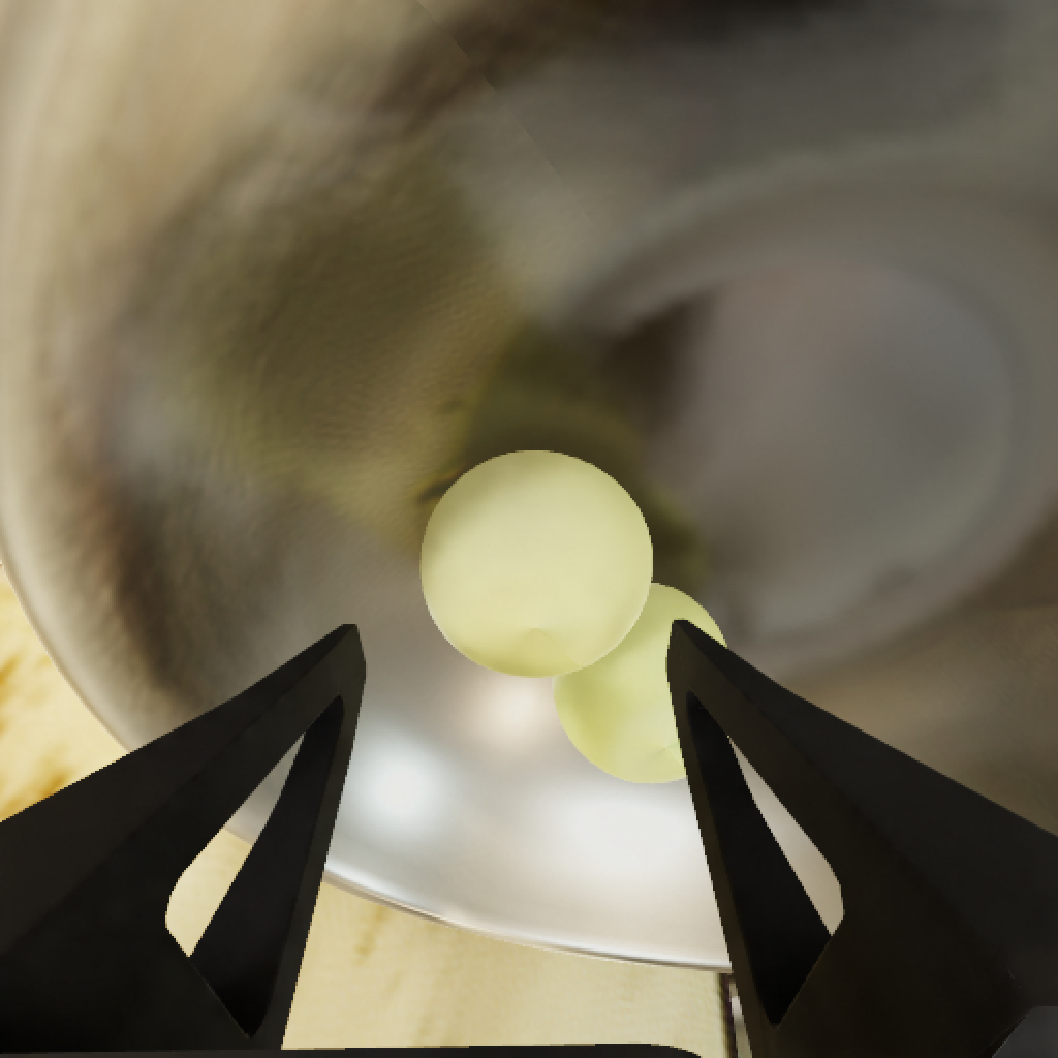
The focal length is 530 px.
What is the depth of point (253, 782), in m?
0.072
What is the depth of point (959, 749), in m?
0.169
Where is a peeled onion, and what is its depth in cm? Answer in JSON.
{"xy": [546, 569], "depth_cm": 10.9}
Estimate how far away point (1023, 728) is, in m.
0.159
